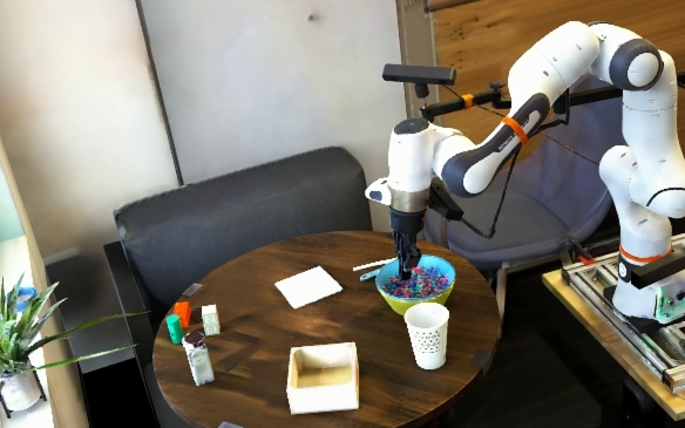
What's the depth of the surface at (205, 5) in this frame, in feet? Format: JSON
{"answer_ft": 10.4}
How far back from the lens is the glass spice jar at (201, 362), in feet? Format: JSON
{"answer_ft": 6.1}
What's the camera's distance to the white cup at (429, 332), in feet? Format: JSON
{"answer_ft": 5.8}
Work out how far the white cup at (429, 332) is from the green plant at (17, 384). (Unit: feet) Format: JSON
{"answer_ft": 3.3}
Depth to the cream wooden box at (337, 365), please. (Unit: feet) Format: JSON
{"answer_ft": 6.1}
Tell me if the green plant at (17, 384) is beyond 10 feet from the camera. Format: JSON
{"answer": false}
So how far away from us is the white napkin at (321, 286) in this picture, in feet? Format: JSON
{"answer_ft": 7.0}
